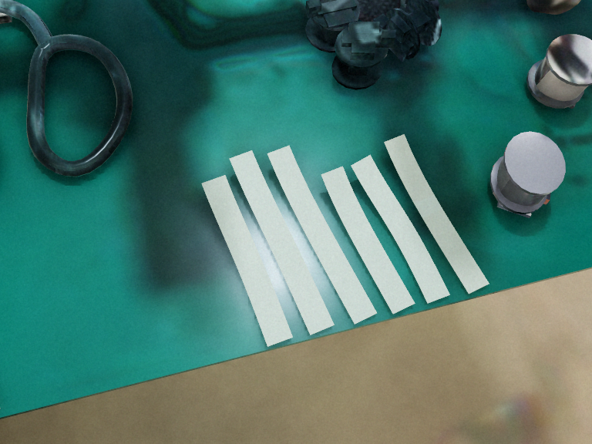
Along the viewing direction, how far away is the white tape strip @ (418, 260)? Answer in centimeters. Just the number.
31.1
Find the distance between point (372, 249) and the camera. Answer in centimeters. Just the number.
31.1
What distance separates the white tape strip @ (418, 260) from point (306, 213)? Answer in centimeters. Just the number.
6.0
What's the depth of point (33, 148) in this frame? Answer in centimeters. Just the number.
31.7
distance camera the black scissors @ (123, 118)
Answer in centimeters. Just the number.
32.7
